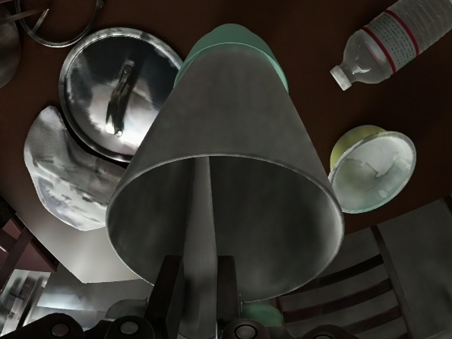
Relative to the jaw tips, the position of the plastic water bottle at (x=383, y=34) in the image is higher.
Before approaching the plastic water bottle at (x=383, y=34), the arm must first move 17.7 cm to the right and 12.9 cm up.
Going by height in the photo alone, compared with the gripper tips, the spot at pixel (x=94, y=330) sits lower.
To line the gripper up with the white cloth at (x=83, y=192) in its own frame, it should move 20.0 cm to the left and 8.4 cm down.
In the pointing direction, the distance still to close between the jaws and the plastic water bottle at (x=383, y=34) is 18.5 cm.
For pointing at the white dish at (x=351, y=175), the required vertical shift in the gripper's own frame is down.
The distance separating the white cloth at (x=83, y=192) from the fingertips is 36.1 cm.
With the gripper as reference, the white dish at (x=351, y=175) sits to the right.
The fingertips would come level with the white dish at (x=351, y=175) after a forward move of 28.2 cm.
